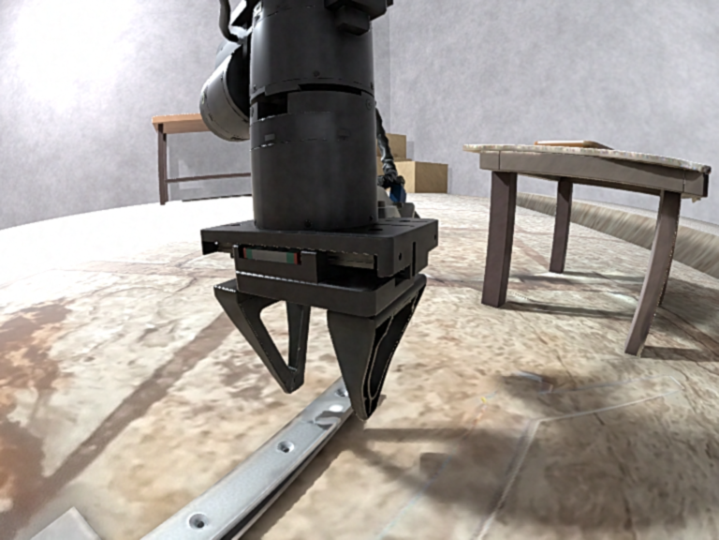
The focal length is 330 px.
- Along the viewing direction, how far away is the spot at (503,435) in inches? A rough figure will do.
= 7
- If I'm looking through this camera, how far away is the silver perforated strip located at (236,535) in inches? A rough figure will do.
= 4
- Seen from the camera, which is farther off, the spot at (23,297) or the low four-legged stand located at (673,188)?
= spot at (23,297)
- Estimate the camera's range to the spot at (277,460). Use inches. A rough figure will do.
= 6
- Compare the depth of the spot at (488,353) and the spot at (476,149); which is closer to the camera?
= spot at (488,353)
